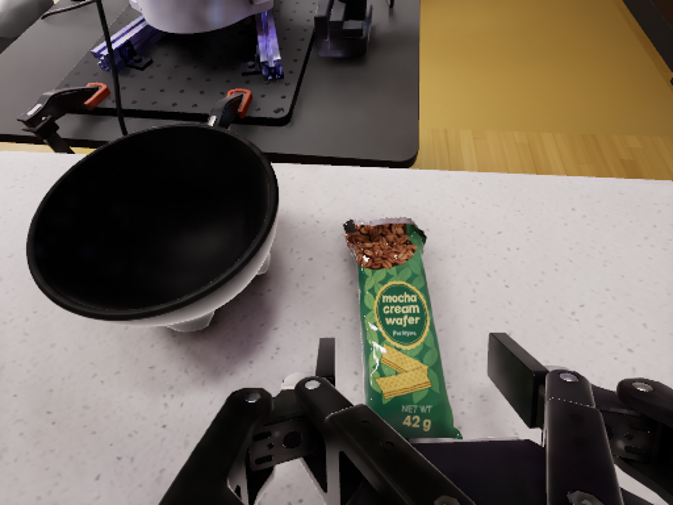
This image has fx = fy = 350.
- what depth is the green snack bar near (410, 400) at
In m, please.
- 0.161 m
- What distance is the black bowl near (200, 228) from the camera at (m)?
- 0.232 m
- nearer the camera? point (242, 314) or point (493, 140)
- Point (242, 314)
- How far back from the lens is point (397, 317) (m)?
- 0.181 m
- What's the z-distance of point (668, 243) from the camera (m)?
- 0.228 m
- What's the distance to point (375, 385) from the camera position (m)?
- 0.164 m
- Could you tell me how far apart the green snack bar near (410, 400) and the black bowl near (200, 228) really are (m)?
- 0.164 m
